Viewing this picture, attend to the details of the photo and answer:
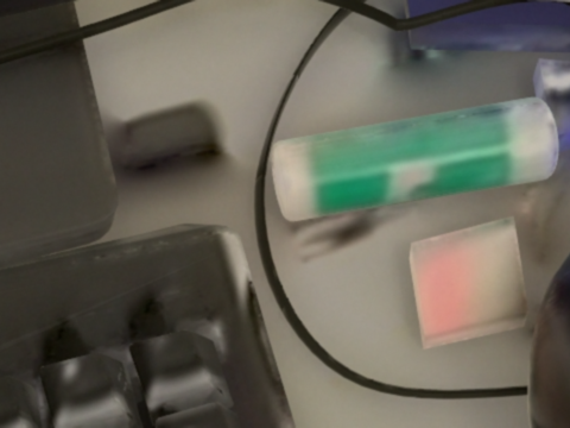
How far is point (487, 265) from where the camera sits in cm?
24.4

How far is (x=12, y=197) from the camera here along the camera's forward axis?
25.2cm

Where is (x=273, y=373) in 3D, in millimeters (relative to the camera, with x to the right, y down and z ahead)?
(-2, 34, 219)

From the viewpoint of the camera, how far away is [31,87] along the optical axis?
274 millimetres

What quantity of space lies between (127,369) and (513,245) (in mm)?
95

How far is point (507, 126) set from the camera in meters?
0.252

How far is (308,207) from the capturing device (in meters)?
0.248

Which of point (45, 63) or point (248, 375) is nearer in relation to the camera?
point (248, 375)

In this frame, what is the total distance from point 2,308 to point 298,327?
66 millimetres

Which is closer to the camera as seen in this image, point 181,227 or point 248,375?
point 248,375

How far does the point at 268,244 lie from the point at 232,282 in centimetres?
1.8

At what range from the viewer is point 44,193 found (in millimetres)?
253

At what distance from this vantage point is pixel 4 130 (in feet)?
0.870

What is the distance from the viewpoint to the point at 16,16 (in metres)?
0.291

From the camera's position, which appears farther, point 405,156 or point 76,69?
point 76,69

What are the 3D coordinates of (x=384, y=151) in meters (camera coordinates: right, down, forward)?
(0.024, -0.015, 0.247)
